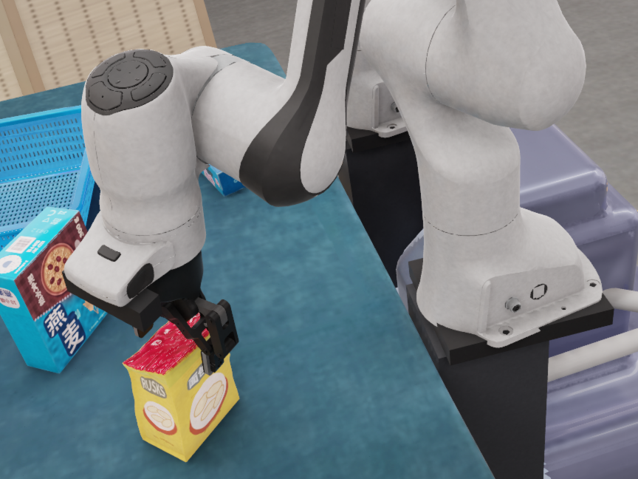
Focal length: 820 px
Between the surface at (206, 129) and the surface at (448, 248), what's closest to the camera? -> surface at (206, 129)
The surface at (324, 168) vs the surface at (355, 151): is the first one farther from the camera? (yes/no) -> no
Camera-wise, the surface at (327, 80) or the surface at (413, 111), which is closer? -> surface at (327, 80)
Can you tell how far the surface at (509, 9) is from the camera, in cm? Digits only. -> 72.9
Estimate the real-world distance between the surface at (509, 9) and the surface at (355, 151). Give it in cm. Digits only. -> 64.8
